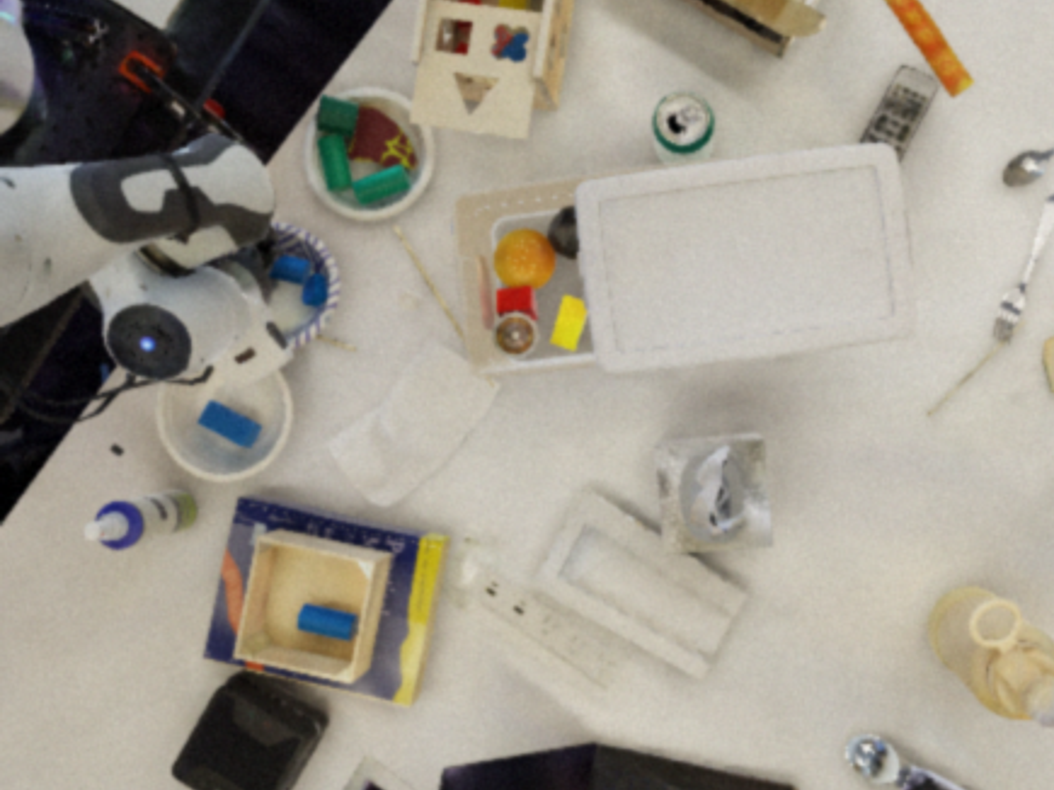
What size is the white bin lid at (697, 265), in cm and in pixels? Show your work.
True span ≈ 33.8 cm
Endpoints: (581, 280), (910, 238)
Span in the image = √((910 − 581)² + (280 − 238)²) = 332 px
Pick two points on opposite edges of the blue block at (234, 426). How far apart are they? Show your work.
True span ≈ 6.5 cm
Endpoints: (203, 411), (256, 437)
Span in the image = √((256 − 203)² + (437 − 411)²) = 59 px
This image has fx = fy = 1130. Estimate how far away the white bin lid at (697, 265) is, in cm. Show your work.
Depth = focal length × true span ÷ span in the image = 1130 × 33.8 ÷ 332 = 115.0 cm
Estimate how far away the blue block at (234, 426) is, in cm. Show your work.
Depth = focal length × true span ÷ span in the image = 1130 × 6.5 ÷ 59 = 124.5 cm
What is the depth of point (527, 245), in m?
1.27
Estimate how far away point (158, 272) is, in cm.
98.0
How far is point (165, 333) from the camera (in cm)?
94.1
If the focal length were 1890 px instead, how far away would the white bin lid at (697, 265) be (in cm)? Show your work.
Depth = focal length × true span ÷ span in the image = 1890 × 33.8 ÷ 332 = 192.4 cm
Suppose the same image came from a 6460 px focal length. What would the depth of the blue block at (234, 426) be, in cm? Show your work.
Depth = focal length × true span ÷ span in the image = 6460 × 6.5 ÷ 59 = 711.7 cm
